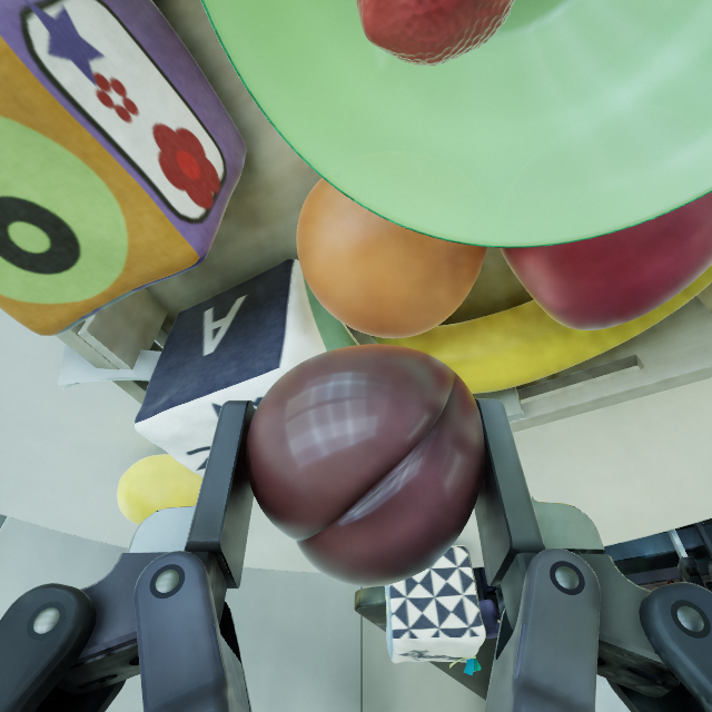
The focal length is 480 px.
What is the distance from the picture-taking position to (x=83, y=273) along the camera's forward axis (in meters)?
0.15

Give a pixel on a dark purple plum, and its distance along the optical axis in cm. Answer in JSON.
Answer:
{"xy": [318, 471], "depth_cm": 9.2}

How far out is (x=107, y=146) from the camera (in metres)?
0.12

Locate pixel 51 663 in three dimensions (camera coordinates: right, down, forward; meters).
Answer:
(-0.047, 0.048, 0.074)

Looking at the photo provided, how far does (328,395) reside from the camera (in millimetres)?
96

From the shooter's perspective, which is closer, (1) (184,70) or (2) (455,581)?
(1) (184,70)

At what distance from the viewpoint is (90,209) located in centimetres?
13.3

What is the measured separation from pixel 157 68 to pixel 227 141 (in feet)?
0.10

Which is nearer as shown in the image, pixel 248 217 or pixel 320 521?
pixel 320 521

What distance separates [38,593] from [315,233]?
12.3cm

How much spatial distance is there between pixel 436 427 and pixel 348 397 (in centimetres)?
1.9

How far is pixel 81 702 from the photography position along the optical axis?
0.291 feet

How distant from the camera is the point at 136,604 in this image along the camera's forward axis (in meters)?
0.08

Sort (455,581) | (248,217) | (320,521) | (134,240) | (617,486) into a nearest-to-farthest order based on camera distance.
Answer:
(320,521), (134,240), (248,217), (617,486), (455,581)

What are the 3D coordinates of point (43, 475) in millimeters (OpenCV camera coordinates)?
(-250, 96, 382)

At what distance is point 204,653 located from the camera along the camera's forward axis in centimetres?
7.5

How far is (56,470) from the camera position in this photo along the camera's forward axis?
37.6 cm

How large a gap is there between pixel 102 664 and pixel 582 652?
0.08 metres
